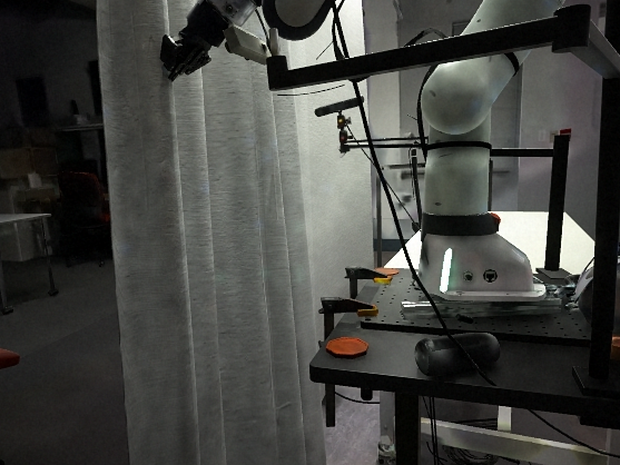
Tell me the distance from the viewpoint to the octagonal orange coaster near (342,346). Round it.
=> 28 in
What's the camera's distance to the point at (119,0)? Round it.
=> 33 in
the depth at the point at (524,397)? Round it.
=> 23 in
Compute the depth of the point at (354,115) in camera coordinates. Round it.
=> 101 in
